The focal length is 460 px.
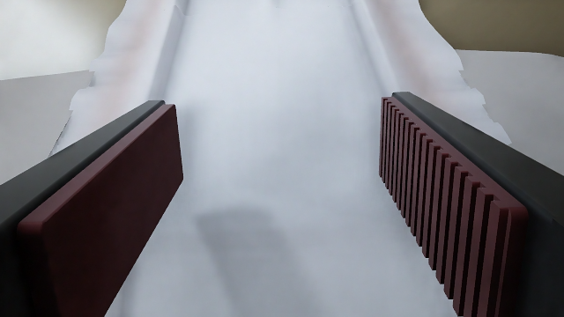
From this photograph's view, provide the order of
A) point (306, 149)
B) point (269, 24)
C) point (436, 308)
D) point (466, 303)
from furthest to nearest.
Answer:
point (269, 24) > point (306, 149) > point (436, 308) > point (466, 303)

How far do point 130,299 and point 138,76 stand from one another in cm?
7.3

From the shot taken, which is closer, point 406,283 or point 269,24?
point 406,283

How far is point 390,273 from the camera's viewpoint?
124mm

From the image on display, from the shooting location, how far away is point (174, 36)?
0.528ft

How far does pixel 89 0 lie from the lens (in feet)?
0.592

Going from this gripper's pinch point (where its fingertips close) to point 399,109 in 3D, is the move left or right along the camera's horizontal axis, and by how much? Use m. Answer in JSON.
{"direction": "right", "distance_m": 0.027}

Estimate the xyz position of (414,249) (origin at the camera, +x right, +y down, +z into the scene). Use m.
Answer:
(0.037, 0.025, 0.127)

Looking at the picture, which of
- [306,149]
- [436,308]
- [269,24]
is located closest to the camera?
[436,308]

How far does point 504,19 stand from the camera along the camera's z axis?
16.9 cm

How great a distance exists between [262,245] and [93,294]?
0.066m

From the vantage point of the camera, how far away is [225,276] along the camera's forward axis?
0.411ft

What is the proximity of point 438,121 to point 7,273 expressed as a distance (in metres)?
0.074

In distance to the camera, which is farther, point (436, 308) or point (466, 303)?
point (436, 308)

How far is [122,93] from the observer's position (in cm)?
15.4

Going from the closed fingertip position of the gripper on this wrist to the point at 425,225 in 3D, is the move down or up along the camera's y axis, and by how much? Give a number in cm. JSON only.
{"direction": "down", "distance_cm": 1.8}

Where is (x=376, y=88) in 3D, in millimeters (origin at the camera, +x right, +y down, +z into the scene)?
(31, -23, 150)

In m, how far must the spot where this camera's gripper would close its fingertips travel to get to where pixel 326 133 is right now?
0.024

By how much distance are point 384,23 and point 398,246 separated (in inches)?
3.12

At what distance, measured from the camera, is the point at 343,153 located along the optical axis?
0.139m

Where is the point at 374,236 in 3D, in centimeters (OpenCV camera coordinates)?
(2.6, 2.2, 12.8)

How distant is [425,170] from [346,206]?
51 mm

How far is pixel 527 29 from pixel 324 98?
8.2cm

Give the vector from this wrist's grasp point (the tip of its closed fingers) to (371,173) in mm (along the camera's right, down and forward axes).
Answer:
(27, 10, 13)

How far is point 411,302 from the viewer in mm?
121

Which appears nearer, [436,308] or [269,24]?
[436,308]

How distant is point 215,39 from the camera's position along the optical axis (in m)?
0.162
